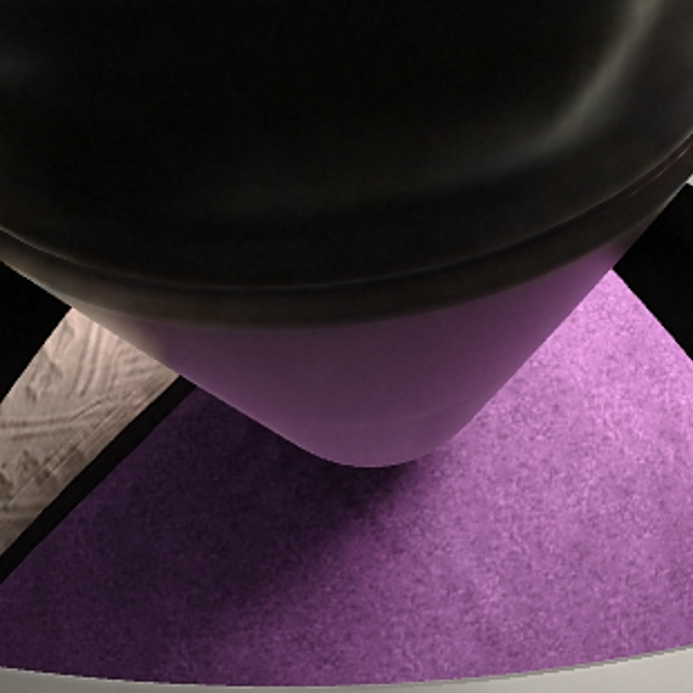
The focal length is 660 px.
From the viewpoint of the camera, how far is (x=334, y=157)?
32 mm

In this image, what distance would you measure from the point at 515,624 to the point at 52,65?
208 mm

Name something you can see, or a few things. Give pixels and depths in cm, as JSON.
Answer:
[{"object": "steel travel mug", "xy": [289, 372], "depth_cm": 5.7}]

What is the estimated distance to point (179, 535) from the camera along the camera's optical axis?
20.6 centimetres

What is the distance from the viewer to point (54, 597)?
7.80 inches

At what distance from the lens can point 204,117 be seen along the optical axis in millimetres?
29

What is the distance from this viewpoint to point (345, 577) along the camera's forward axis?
0.202 metres

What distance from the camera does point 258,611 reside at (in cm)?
19.9

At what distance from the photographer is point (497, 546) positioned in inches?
8.00

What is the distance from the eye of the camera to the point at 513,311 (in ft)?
0.165

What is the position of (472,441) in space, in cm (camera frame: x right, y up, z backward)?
(4.2, -3.1, -21.4)

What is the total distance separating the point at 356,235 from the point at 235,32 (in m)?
0.014

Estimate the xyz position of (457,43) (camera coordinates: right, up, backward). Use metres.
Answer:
(0.005, 0.013, -0.027)

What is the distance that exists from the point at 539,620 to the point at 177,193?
200 millimetres
